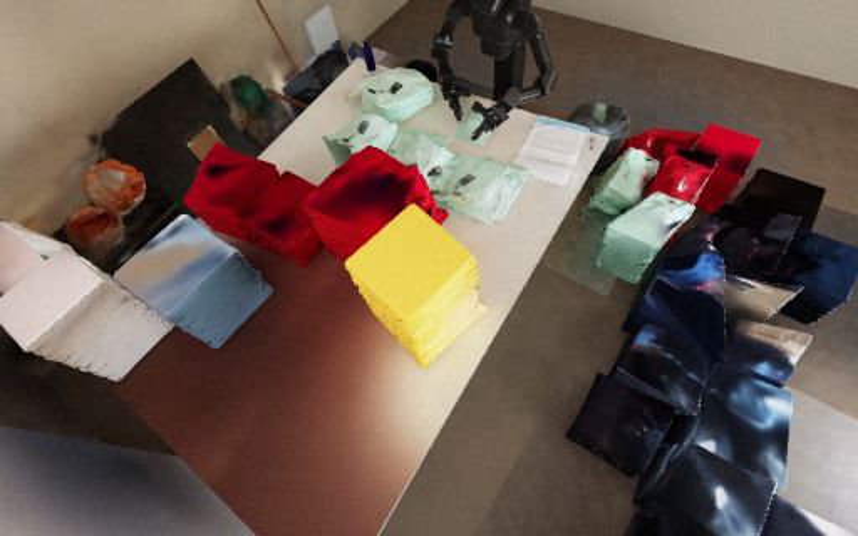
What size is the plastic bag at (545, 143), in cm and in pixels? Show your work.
Actual size ≈ 30.6 cm
Opposite edges: (528, 135), (576, 158)
Size in the image = sqrt((576 - 528)^2 + (158 - 135)^2) = 53 px
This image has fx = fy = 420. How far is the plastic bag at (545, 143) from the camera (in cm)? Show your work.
Depth = focal length * actual size / size in the image = 420 * 30.6 / 53 = 242.5 cm
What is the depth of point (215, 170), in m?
2.195
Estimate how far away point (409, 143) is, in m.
2.343
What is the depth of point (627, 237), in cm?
259.5
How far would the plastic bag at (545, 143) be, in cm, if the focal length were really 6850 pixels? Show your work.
Depth = focal length * actual size / size in the image = 6850 * 30.6 / 53 = 3954.9 cm
